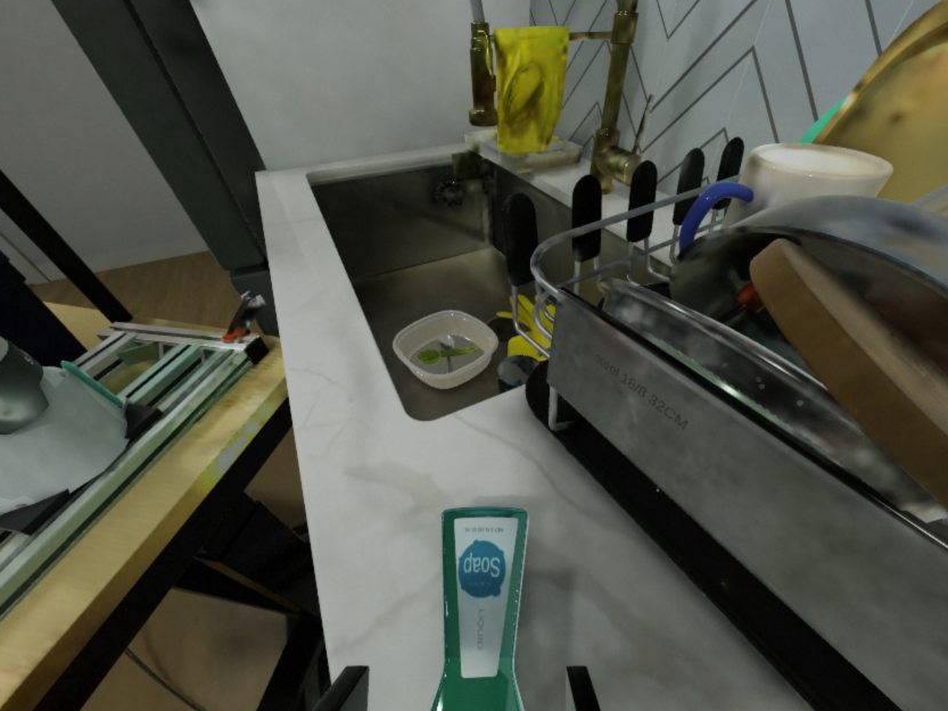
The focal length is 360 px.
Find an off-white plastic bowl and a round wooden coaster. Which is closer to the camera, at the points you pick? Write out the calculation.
Off-white plastic bowl: at (462, 328), depth ~ 71.7 cm
Round wooden coaster: at (881, 395), depth ~ 7.1 cm
Comparison: 7.1 < 71.7
Closer to the camera: round wooden coaster
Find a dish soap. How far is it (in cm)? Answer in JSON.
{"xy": [484, 668], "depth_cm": 15.6}
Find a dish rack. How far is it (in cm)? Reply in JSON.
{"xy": [831, 547], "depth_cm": 11.4}
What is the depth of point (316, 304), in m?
0.402
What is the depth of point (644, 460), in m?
0.172
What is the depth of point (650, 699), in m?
0.173
